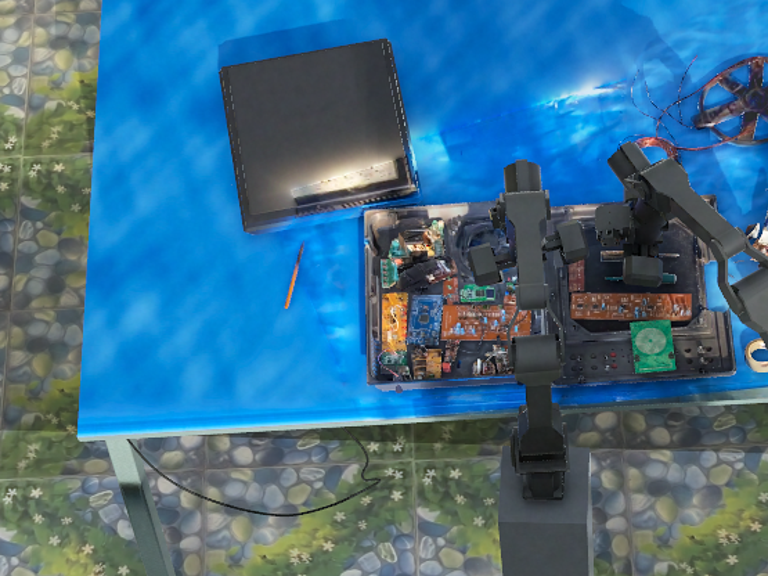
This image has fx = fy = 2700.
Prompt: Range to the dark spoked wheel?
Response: The depth of the dark spoked wheel is 467 cm.

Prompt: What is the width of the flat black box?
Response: Measured across, the flat black box comes to 31 cm.

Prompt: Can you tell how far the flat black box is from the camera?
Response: The distance between the camera and the flat black box comes out to 462 cm.

